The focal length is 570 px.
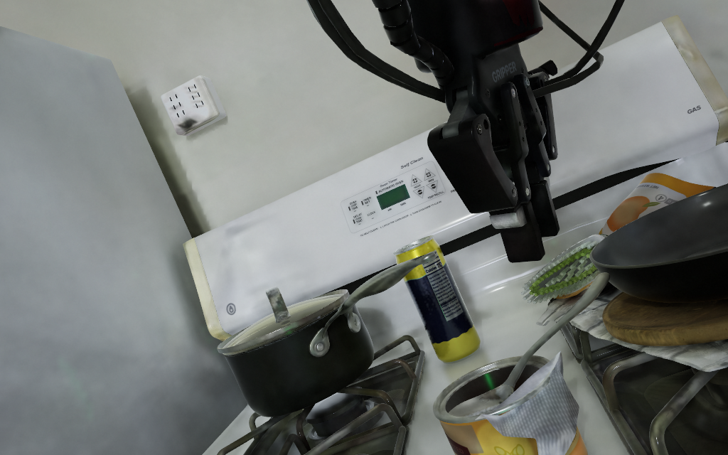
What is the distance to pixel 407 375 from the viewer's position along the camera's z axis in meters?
0.751

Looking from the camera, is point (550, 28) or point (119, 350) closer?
point (119, 350)

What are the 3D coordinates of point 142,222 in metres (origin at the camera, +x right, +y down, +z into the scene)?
(-0.335, -0.008, 0.861)

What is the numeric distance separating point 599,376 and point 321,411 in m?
0.324

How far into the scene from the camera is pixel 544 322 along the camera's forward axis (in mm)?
589

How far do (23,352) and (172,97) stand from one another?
0.588m

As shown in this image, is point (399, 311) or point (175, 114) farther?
point (175, 114)

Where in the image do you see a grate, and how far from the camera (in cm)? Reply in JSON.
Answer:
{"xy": [290, 439], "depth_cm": 54.7}

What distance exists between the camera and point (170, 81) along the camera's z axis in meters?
1.078

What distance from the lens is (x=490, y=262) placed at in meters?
0.806

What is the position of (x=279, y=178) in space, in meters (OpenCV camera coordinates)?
(-0.159, -0.092, 1.063)

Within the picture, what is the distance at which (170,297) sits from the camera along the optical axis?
84.7cm

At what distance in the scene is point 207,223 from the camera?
1.095 meters

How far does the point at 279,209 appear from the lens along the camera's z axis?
0.846 m

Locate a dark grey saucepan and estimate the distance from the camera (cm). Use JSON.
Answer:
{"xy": [273, 371], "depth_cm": 60.5}

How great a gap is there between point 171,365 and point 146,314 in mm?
78

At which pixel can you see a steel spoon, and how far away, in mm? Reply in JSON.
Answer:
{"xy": [493, 395], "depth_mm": 393}

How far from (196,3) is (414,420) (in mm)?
860

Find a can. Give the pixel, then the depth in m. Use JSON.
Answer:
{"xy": [439, 288], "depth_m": 0.667}

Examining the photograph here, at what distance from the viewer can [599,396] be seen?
0.437m

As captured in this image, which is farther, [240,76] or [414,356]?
[240,76]
